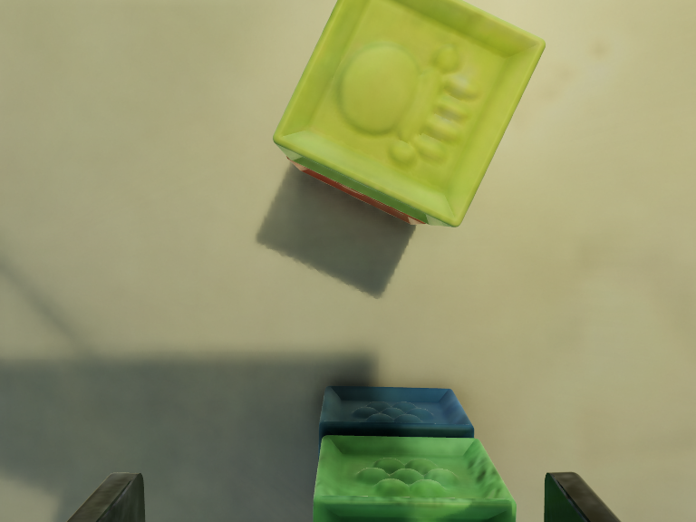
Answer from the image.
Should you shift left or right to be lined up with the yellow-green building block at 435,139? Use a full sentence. In the photo, the yellow-green building block at 435,139 is found to the right of the gripper.
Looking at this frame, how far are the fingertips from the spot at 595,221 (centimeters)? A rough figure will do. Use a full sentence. The Euclidean distance from the gripper fingertips to the spot at 595,221 is 18cm.
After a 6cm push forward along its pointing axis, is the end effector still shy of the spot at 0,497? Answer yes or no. Yes.
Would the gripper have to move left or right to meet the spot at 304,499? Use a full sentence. Aligning the TCP with the spot at 304,499 requires a shift to the left.
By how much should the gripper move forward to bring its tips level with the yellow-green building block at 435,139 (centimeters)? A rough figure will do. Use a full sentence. The gripper's remaining advance to be level with the yellow-green building block at 435,139 is 3cm.
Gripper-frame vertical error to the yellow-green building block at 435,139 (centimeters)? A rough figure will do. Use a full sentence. According to the wrist camera, the yellow-green building block at 435,139 sits relative to the claw's center line at 8cm up.
